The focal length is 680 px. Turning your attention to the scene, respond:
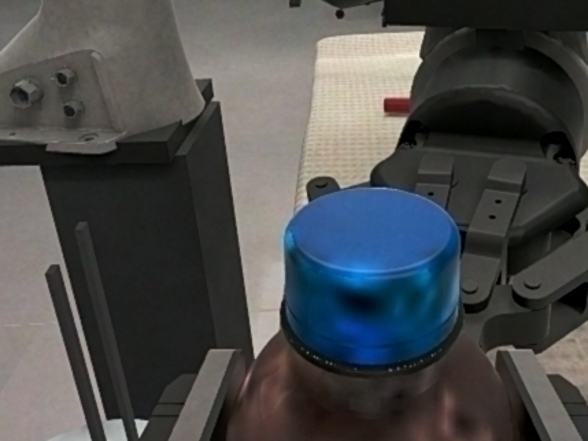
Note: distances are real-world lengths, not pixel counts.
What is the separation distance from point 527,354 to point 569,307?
0.090 meters

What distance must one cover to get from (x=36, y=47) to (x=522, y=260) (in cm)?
51.5

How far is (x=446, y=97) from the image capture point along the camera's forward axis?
260 millimetres

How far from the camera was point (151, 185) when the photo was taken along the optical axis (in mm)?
649

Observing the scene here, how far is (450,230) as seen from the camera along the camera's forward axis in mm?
107

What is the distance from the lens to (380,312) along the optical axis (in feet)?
0.330

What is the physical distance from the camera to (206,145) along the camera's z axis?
694 mm

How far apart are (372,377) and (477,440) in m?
0.023

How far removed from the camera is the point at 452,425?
0.366 feet

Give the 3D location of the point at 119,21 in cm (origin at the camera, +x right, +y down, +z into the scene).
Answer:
(-15.1, -17.5, 59.0)

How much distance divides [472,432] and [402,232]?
35 mm

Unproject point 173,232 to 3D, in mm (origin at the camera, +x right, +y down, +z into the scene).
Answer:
(-115, 9, 673)

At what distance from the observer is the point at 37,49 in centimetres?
60.8

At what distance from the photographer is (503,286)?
0.688 feet

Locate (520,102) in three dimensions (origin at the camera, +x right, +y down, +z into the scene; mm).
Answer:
(86, -45, 248)

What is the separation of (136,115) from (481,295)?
47.8cm

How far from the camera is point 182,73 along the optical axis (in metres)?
0.650
